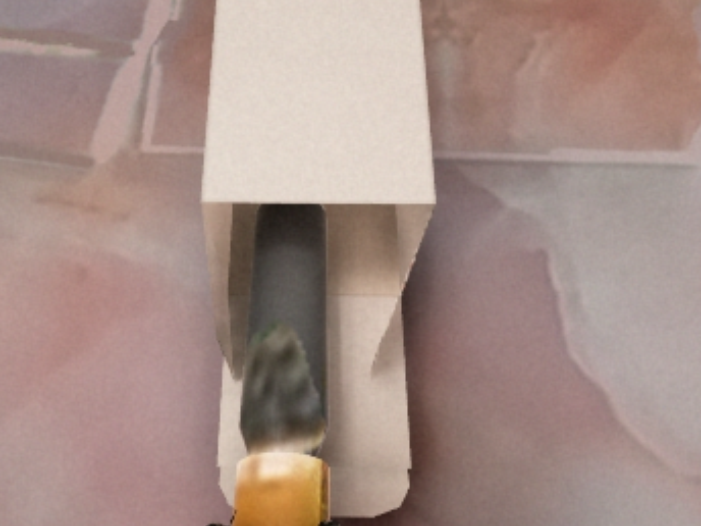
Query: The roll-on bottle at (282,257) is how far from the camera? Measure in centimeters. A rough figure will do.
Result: Approximately 12 cm.
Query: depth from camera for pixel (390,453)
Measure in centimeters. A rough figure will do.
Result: About 13 cm from the camera.
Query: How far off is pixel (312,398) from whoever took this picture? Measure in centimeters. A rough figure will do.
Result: The depth is 11 cm.
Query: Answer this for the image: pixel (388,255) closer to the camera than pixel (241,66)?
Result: No
